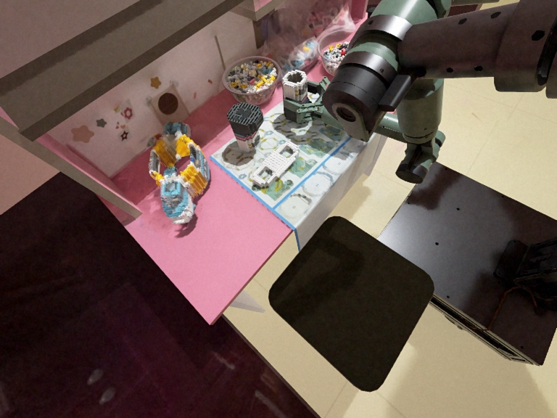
Tell me the distance from the viewpoint to the hollow toy brick structure at column 295, row 90. (in cm) Number only.
54.9
Measure the straight-line distance from pixel column 521, row 91 to the large yellow blue model at column 180, row 206. (in cm) Number only.
50.2
Please tell me the depth of the large yellow blue model at column 180, row 206 as seen from the camera. (in cm) Number only.
48.3
